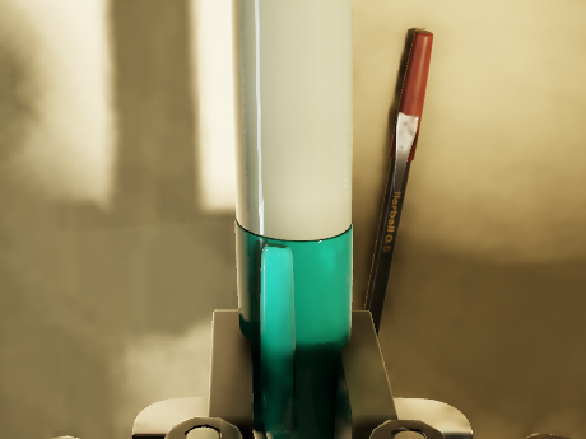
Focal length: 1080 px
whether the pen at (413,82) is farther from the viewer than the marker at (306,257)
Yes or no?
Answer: yes
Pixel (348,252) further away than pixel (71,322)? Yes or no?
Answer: no
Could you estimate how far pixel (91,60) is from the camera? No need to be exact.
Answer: 22 centimeters.
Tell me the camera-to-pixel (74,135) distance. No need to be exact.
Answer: The depth is 23 centimeters.
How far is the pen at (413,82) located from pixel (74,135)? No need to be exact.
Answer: ~25 centimeters
